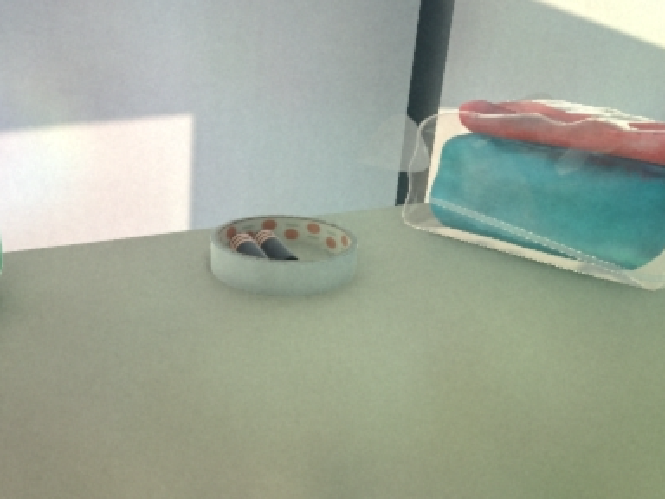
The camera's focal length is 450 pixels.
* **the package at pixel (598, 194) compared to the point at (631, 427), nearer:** The point at (631, 427).
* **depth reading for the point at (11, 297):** 22 cm.
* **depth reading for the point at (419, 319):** 22 cm.
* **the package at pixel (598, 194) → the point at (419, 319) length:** 14 cm.
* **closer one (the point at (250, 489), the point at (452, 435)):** The point at (250, 489).
